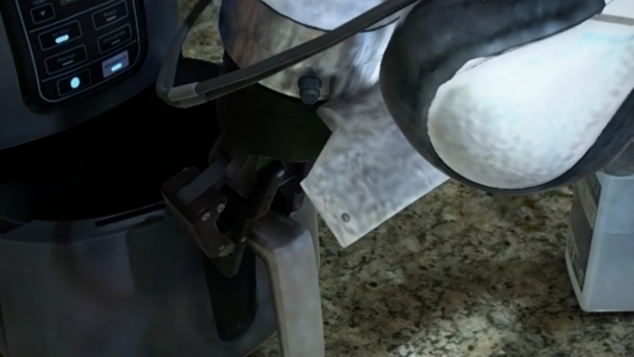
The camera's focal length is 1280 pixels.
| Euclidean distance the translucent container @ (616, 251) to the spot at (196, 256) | 31.9 centimetres |
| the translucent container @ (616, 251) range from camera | 90.4 centimetres |
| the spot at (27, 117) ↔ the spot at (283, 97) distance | 24.4 centimetres |
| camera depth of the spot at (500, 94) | 46.6 centimetres |
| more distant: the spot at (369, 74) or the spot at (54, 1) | The spot at (54, 1) |
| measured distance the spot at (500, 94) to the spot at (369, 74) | 15.3 centimetres |
